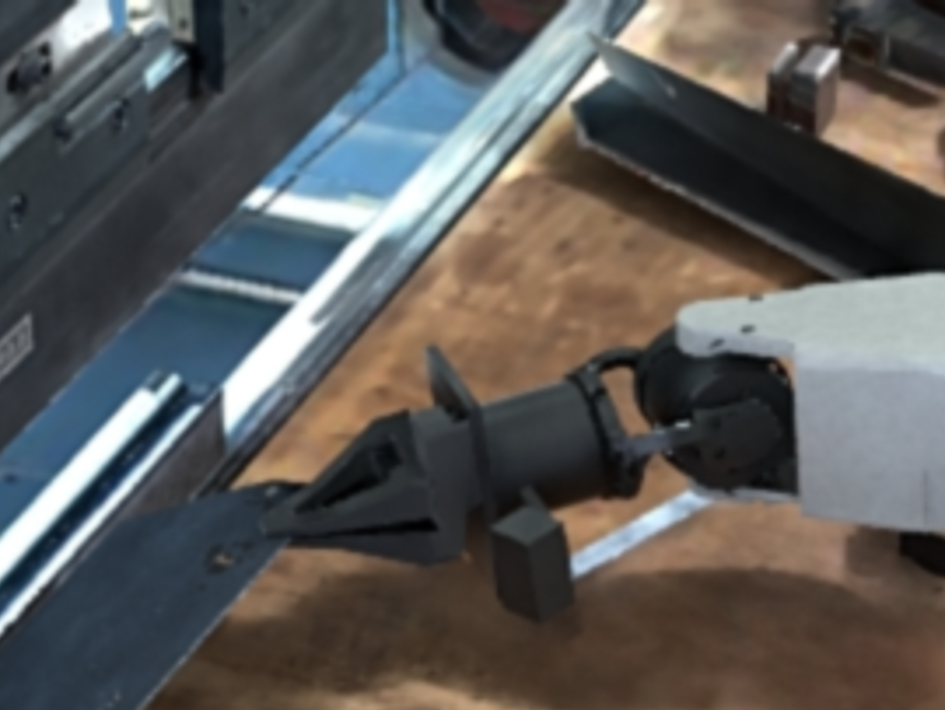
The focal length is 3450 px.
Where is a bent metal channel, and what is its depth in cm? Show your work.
Position in the image: (771, 180)
Endpoints: (819, 272), (871, 160)
Size in pixels = √((871 - 819)² + (272 - 160)²) = 123 px
Actual size ≈ 6.8 cm
Distance from the camera = focal length · actual size / size in pixels = 3450 · 6.8 / 123 = 190.7 cm
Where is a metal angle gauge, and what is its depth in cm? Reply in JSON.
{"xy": [687, 501], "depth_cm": 170.7}
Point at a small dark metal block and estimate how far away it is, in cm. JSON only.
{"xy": [789, 89], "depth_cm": 200.0}
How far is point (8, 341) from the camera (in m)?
1.530
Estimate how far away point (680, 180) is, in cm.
194.5
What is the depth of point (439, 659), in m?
1.615
